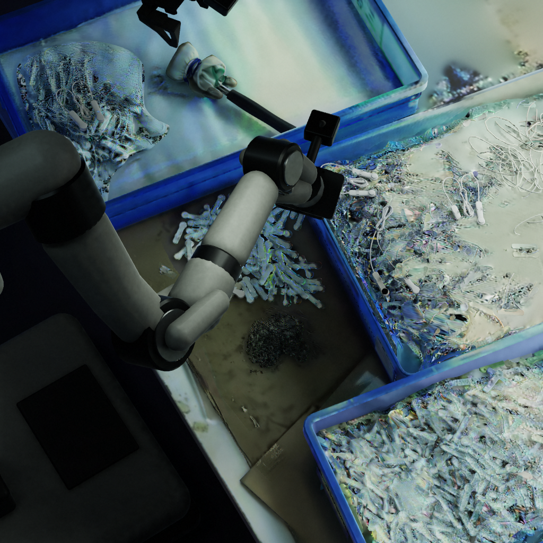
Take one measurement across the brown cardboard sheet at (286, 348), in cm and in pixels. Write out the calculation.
Actual size ≈ 21.2 cm
Opposite edges: (230, 300), (335, 390)
Apparent size = √((335 - 230)² + (390 - 300)²) = 138 px
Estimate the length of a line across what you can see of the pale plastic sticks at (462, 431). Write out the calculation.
Actual size ≈ 6.2 cm
Opposite edges: (441, 431), (486, 432)
Apparent size = √((486 - 441)² + (432 - 431)²) = 45 px
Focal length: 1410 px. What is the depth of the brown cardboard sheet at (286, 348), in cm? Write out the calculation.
Distance = focal length · actual size / apparent size = 1410 · 21.2 / 138 = 216.6 cm
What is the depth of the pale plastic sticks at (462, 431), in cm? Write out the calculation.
Distance = focal length · actual size / apparent size = 1410 · 6.2 / 45 = 194.3 cm
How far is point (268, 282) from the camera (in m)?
2.140
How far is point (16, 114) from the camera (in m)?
2.178
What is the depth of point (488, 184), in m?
2.160
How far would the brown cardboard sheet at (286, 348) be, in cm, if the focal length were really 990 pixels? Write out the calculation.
Distance = focal length · actual size / apparent size = 990 · 21.2 / 138 = 152.1 cm
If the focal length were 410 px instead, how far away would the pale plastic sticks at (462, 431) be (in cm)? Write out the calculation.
Distance = focal length · actual size / apparent size = 410 · 6.2 / 45 = 56.5 cm
